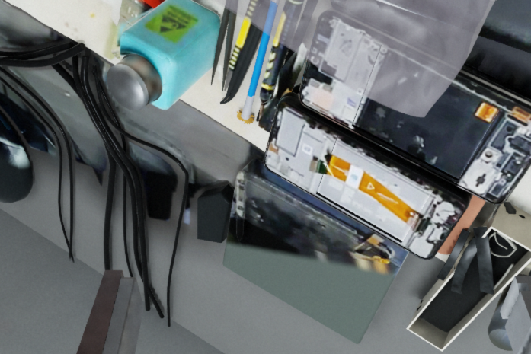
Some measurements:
Q1. Could you figure out which of the black cable near 104,139 and the small white box near 523,234 is farther away? Answer in JSON.
A1. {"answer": "black cable"}

Q2. 2 cm wide hole, the small white box near 523,234 pass or not
Answer in JSON.
A2. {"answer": false}

Q3. Please determine how far apart the small white box near 523,234 and the black cable near 104,139 are. (Unit: centimeters) Answer in JSON.
A3. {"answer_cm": 40.4}

